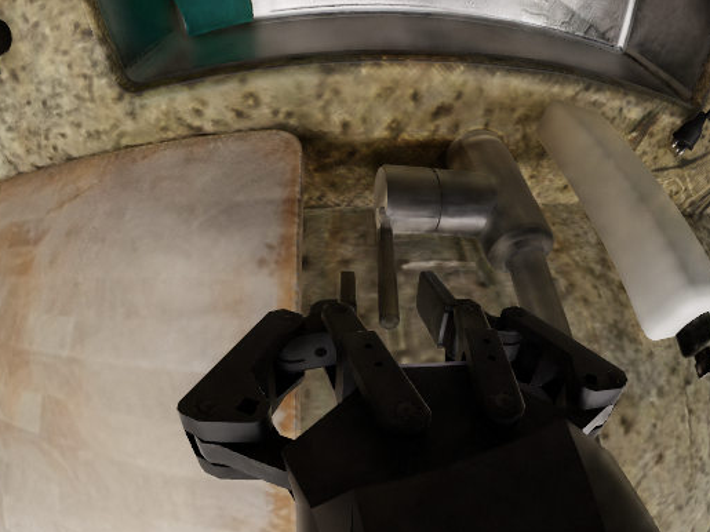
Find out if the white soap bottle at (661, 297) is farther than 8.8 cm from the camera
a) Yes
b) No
a

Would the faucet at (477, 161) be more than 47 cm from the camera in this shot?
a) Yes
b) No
b

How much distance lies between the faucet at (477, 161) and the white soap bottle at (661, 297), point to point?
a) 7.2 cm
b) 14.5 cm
b

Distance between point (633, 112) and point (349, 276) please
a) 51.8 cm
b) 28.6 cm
b

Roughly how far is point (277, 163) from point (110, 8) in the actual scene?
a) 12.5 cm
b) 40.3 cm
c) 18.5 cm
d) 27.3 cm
c

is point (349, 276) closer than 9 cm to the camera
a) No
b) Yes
a

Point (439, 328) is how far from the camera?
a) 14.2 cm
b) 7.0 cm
a

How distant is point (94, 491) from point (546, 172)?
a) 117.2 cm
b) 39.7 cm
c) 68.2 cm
b

